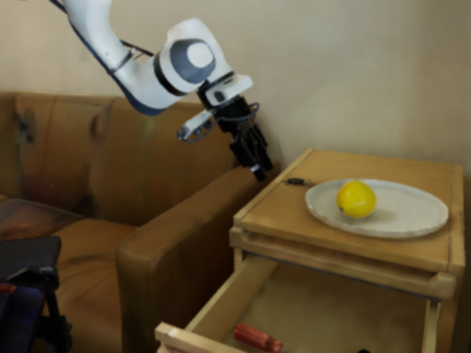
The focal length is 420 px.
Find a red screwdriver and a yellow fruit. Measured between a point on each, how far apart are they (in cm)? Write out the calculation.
Red screwdriver: at (256, 336), depth ≈ 75.1 cm
Yellow fruit: at (356, 204), depth ≈ 78.2 cm
Offset in the image plane ≈ 30.1 cm
Depth offset = 78.2 - 75.1 = 3.1 cm
Distance = sqrt(offset in the image plane^2 + depth offset^2) = sqrt(30.1^2 + 3.1^2) = 30.3 cm
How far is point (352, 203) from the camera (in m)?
0.784
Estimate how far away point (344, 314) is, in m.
0.841
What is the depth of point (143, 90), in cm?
79.5
